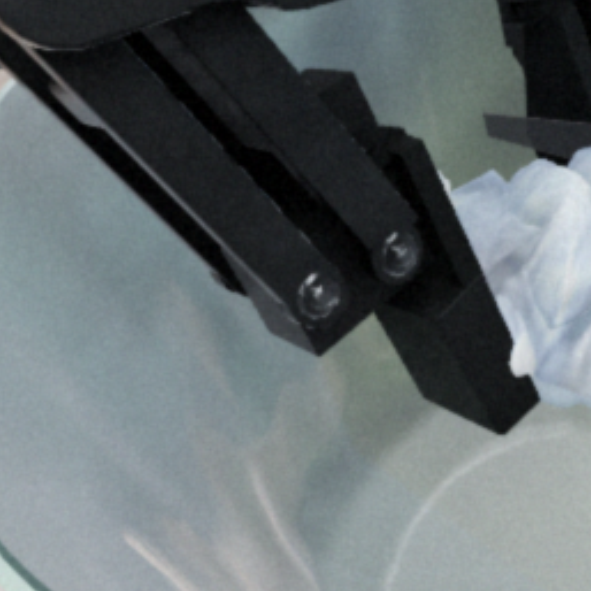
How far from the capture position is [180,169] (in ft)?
0.30

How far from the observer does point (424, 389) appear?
0.13 m

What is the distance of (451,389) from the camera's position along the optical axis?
120 mm

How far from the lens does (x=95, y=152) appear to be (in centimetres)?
10.3

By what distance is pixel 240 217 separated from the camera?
95 mm

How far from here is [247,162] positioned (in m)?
0.11
